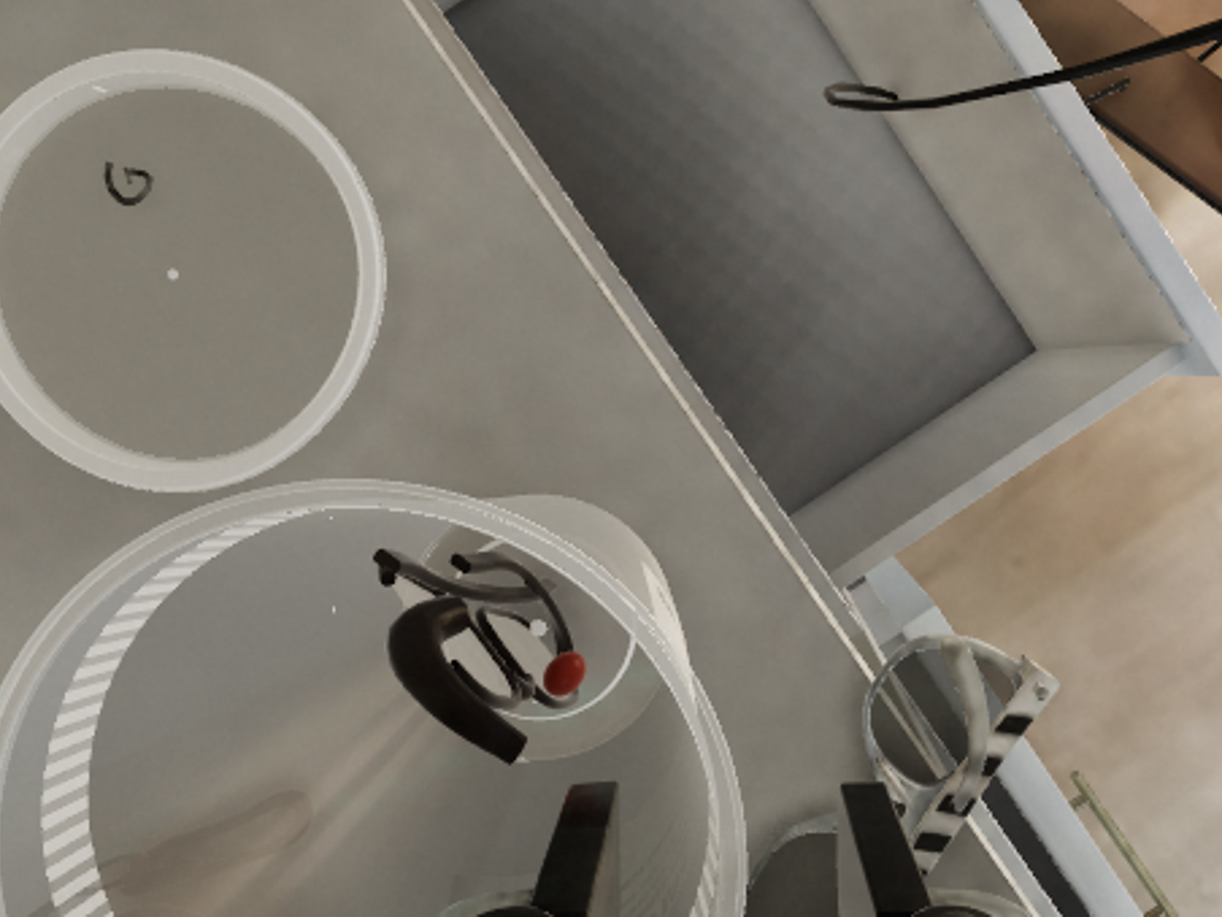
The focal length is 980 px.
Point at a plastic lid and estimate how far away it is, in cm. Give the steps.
Location: (82, 309)
Edges: (5, 108), (324, 427)
Size in the image = sqrt((324 - 5)^2 + (427 - 108)^2) = 451 px
Real size: about 11.8 cm
Distance = focal length * real size / size in the image = 980 * 11.8 / 451 = 25.6 cm
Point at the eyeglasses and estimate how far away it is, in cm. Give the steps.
Location: (982, 704)
Edges: (868, 690), (992, 777)
Size in the image = sqrt((992 - 868)^2 + (777 - 690)^2) = 151 px
Real size: about 3.9 cm
Distance = focal length * real size / size in the image = 980 * 3.9 / 151 = 25.3 cm
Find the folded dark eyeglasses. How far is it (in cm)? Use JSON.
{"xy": [490, 655], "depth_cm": 21.0}
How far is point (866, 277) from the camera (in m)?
0.76
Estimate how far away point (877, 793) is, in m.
0.14
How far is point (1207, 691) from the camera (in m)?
0.91
